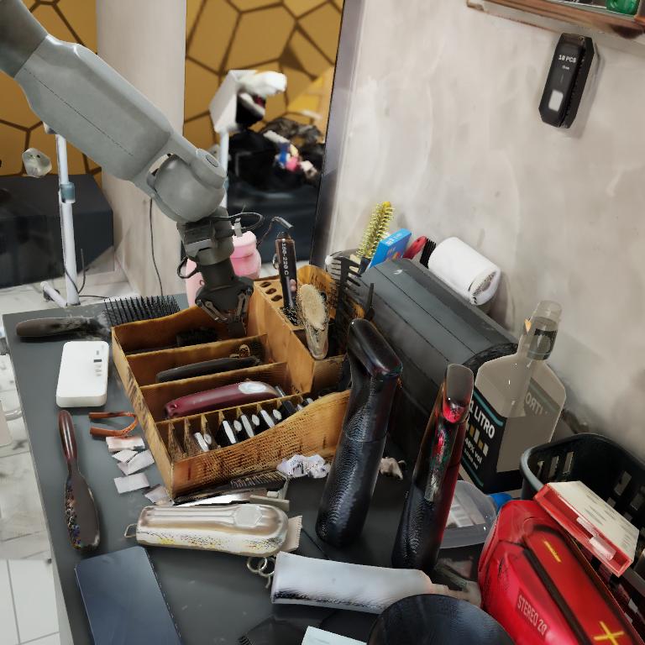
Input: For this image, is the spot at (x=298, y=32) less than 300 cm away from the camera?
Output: Yes
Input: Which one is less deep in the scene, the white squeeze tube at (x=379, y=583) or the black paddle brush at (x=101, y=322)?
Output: The white squeeze tube
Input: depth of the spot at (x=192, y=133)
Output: About 210.5 cm
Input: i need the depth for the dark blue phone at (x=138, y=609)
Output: About 70.5 cm
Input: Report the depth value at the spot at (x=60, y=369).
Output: About 104.2 cm
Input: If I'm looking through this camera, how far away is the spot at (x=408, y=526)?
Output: About 75.8 cm
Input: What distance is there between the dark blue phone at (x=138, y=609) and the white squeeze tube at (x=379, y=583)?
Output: About 24.8 cm
